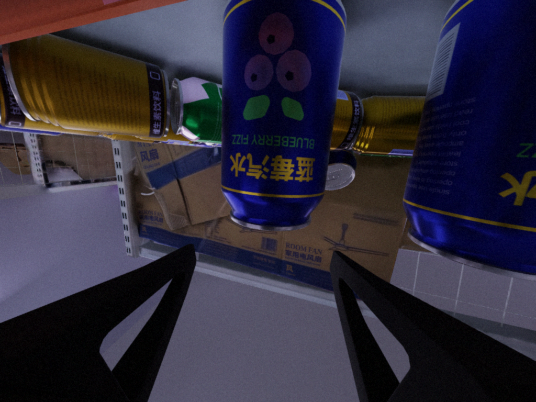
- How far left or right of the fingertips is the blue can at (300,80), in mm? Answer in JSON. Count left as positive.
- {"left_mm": -17}
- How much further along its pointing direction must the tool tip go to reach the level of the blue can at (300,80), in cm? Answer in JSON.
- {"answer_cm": 1.0}
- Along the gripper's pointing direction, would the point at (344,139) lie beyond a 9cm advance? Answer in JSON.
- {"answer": true}
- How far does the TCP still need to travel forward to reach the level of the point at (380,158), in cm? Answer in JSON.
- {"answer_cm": 23.5}
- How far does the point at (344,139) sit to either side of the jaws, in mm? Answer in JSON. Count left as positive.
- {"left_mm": -82}
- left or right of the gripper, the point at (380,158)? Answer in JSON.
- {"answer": "right"}
